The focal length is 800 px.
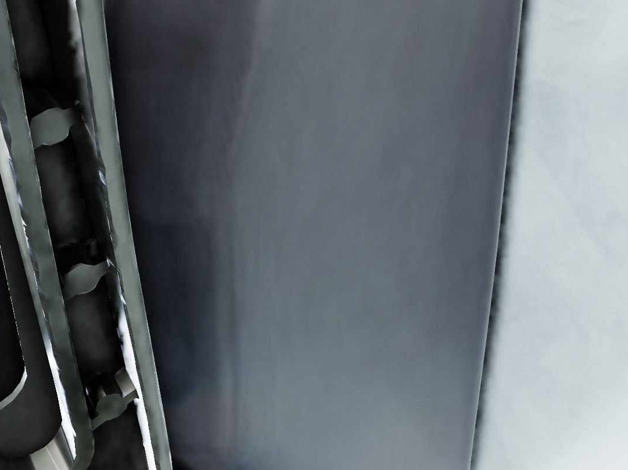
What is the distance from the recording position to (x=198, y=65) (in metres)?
0.07

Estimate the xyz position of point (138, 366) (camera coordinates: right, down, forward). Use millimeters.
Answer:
(-15, 11, 69)

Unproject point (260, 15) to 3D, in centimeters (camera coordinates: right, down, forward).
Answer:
(-0.5, -1.9, 6.8)

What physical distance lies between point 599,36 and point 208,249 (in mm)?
43

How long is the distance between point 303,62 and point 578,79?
1.14 inches

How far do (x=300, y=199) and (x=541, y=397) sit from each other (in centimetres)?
4.2

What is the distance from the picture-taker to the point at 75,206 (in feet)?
0.22

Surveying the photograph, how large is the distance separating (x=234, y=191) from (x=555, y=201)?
0.121ft

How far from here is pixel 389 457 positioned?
3.86 inches

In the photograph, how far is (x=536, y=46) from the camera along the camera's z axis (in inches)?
3.34

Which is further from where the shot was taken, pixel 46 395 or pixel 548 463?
pixel 548 463

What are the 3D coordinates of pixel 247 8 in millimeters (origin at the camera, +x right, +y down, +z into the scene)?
(-6, -19, 68)

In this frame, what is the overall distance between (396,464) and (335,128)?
46mm

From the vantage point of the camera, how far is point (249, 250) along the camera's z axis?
76 millimetres

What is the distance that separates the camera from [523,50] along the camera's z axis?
0.09 metres

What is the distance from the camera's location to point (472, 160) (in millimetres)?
86

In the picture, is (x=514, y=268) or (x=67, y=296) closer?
(x=67, y=296)

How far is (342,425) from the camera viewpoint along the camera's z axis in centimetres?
9.1

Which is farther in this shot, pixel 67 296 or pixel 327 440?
pixel 327 440

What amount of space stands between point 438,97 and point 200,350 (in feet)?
0.12

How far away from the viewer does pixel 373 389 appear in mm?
92
